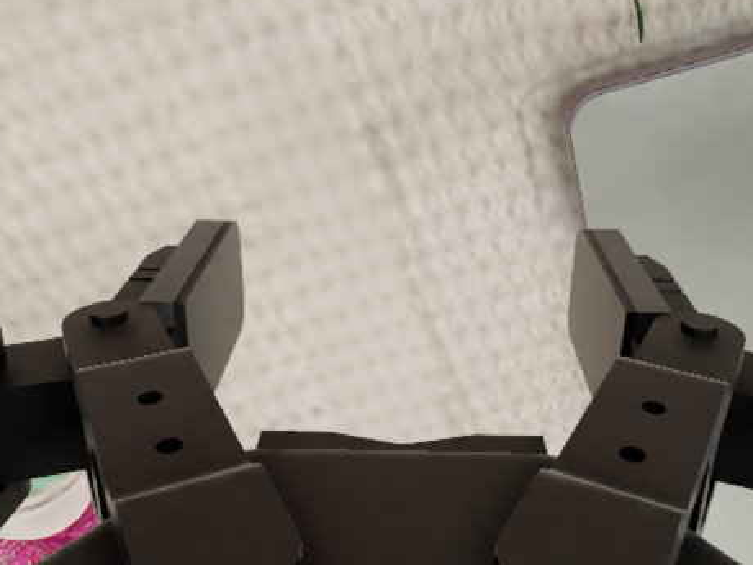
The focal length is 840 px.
**Question:** How far left/right must the TCP travel to sit in line with the surface at x=126, y=81? (Unit: centimetres) Leave out the unit. Count right as positive.
**Answer:** -7.5

**Question:** How much should the hand move in the plane at right angles to the fingers to point right at the surface at x=315, y=346? (Unit: centimetres) Leave out the unit. Count right and down as positive.
**Answer:** [-3.2, 6.9]

**Question:** Advance the TCP 6.5 cm along its approach direction: would it remain short of the surface at x=126, y=81? True or false?
**Answer:** True

**Question:** Along the approach direction, how far must the gripper still advance to reach the surface at x=315, y=346? (Unit: centimetres) Leave out the unit.
**Answer:** 9.9

**Question:** As the gripper's camera sees it, which way, up or down, to aim at the surface at x=126, y=81?
**Answer:** up

